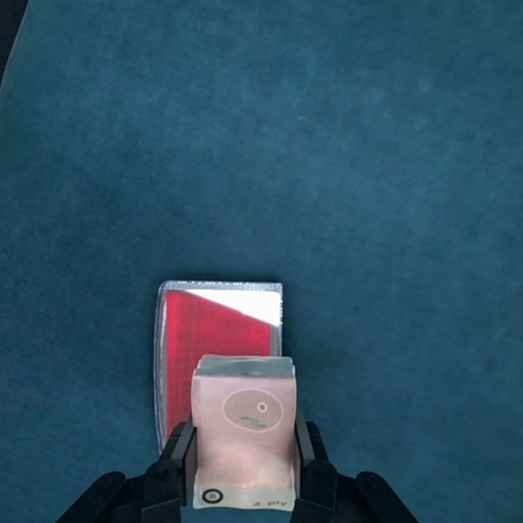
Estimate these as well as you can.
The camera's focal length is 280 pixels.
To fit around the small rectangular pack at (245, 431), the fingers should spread 4.9 centimetres.
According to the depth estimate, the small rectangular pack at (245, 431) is 14.2 centimetres from the camera.
